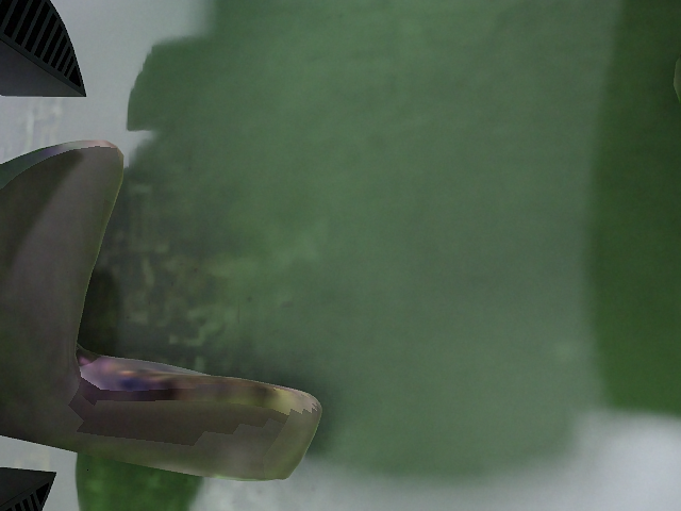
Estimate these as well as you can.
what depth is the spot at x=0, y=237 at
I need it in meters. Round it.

0.14 m

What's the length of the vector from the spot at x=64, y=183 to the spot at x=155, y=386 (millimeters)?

57 mm

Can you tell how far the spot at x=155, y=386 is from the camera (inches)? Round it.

6 in

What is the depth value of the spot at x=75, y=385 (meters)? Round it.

0.15 m

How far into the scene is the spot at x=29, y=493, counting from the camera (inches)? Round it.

6 in

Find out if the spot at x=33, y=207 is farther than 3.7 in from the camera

Yes

